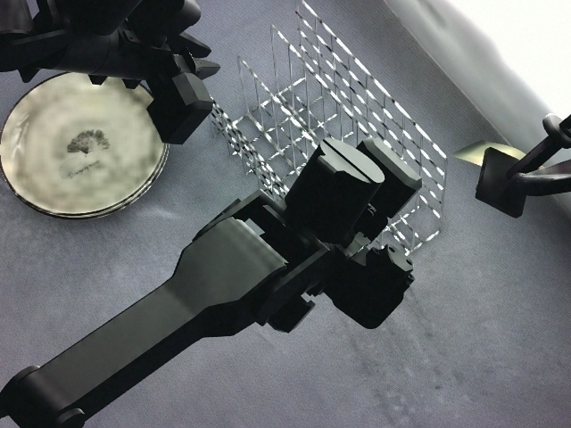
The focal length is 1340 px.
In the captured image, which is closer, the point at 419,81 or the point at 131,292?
the point at 131,292

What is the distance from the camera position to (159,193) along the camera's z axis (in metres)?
1.414

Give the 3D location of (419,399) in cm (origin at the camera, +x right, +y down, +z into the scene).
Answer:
(12.9, 17.8, 129.4)

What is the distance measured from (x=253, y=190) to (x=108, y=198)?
0.152 m

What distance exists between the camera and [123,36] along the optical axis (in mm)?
1214

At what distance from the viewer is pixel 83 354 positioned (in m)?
0.917

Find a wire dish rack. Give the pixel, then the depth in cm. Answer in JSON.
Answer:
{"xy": [307, 108], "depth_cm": 139.5}

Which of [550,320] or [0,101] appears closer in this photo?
[550,320]

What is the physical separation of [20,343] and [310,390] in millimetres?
295

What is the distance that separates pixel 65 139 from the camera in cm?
143.4

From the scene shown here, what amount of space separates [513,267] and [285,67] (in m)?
0.339

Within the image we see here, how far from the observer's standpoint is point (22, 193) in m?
1.388

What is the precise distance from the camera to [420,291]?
4.412ft

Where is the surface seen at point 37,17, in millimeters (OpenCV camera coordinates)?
(-219, -174, 1189)

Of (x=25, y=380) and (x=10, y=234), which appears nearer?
(x=25, y=380)

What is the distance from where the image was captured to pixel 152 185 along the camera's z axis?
4.657ft

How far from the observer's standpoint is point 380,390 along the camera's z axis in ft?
4.265

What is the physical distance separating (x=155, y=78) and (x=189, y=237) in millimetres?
203
